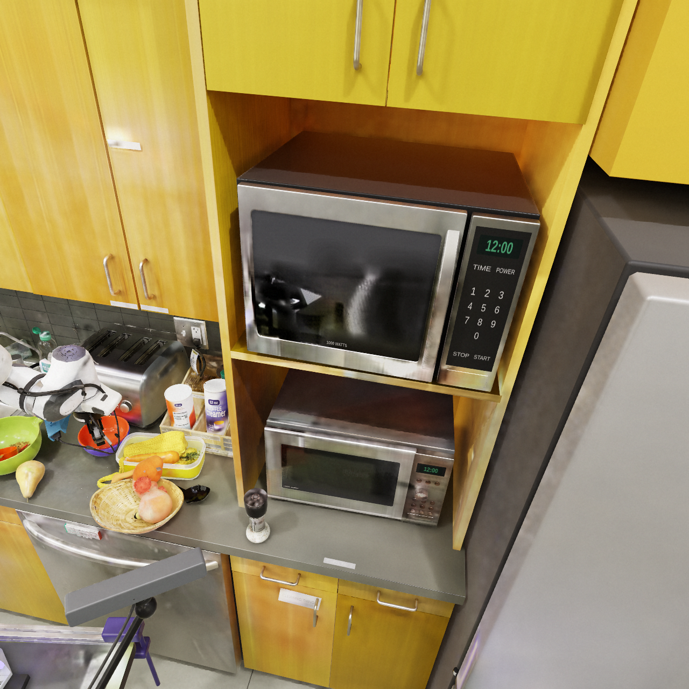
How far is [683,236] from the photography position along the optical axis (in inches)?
25.20

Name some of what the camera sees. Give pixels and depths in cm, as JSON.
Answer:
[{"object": "door", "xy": [301, 642], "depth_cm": 150.6}]

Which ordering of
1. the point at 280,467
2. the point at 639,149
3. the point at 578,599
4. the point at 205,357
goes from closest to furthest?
the point at 639,149, the point at 578,599, the point at 280,467, the point at 205,357

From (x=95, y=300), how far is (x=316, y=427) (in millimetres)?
664

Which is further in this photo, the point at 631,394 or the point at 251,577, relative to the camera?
the point at 251,577

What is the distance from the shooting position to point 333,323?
0.935 metres

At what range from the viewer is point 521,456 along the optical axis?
89.2 centimetres

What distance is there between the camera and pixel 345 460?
48.14 inches

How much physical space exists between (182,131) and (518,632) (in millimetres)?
1157

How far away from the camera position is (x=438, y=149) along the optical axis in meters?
1.112

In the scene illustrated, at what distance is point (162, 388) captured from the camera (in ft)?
5.044

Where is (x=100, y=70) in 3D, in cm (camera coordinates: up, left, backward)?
(53.6, 47.6, -95.5)

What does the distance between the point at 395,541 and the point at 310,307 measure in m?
0.711

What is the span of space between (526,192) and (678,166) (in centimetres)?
28.2

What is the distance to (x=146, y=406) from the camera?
1.487 meters

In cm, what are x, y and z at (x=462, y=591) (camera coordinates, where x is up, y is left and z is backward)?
(-59.4, -28.4, -117.6)

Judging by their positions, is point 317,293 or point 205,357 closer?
point 317,293

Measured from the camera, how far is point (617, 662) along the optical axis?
0.881 m
